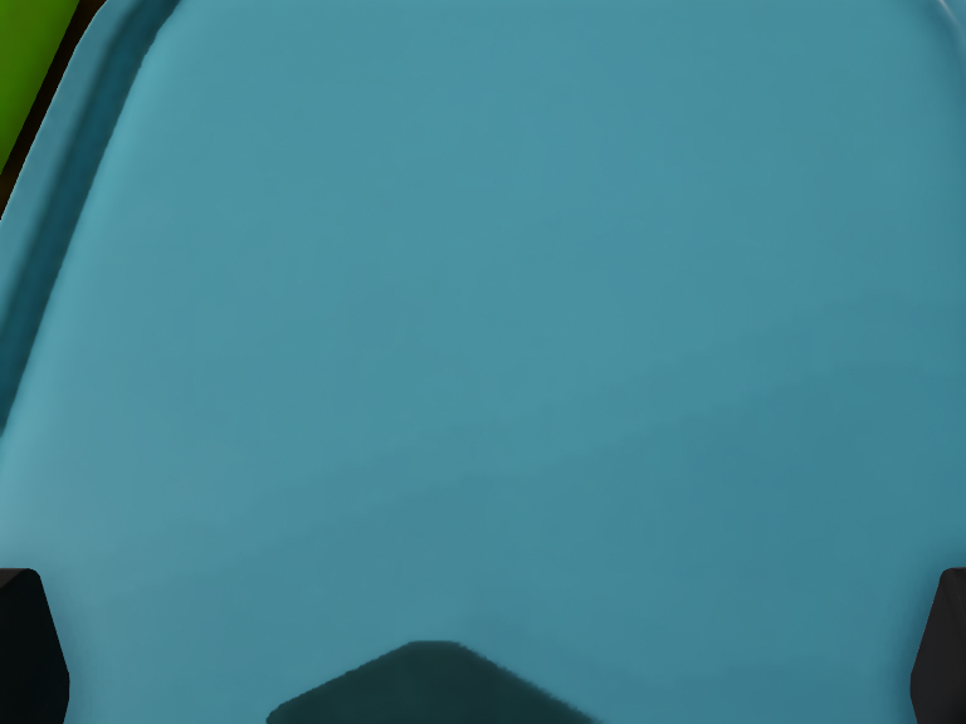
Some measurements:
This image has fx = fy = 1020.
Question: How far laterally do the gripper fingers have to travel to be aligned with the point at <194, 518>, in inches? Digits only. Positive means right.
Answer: -1.2

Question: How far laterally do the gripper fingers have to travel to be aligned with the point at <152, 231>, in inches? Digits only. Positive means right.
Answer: -1.5

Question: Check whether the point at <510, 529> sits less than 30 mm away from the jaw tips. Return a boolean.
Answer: true

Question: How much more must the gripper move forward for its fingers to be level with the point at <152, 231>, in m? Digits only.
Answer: 0.049

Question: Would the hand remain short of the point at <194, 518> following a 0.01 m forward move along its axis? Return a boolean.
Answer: true

